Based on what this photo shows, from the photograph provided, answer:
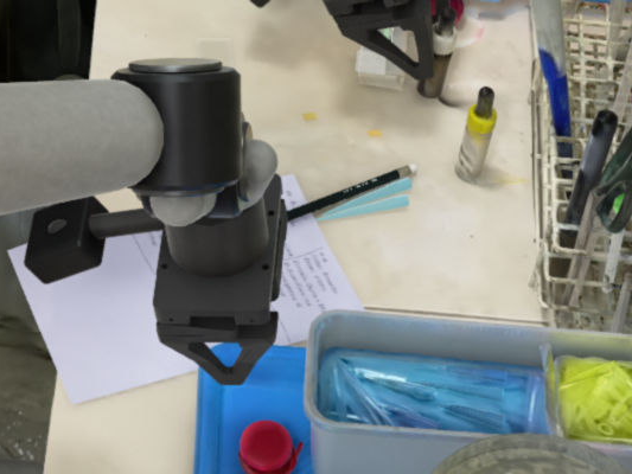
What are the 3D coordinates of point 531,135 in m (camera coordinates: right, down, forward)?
(0.159, -0.075, 1.513)

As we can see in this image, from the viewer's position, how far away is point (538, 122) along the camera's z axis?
1.52 metres

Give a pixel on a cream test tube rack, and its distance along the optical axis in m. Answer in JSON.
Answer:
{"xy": [542, 251], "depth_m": 1.388}

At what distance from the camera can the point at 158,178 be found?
3.240 feet

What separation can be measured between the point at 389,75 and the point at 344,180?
4.02 inches

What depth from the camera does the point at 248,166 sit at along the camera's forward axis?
105.8 cm

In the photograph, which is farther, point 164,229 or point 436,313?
point 436,313

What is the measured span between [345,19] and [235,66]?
0.386 ft

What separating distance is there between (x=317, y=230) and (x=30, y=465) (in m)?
0.80

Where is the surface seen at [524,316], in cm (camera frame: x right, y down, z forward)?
(14.2, 5.5, 140.1)

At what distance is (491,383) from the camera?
4.245 ft

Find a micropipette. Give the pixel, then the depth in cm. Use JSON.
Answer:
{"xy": [554, 72], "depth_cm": 138.2}

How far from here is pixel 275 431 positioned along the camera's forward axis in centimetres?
128.5

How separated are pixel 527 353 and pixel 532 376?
0.049 ft

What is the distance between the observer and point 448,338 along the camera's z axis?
1294 mm

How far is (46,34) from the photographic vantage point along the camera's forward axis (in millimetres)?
2474

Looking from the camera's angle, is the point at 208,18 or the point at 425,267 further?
the point at 208,18

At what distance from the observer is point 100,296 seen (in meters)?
1.37

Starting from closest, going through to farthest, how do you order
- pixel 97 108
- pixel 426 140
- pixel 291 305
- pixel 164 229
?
1. pixel 97 108
2. pixel 164 229
3. pixel 291 305
4. pixel 426 140
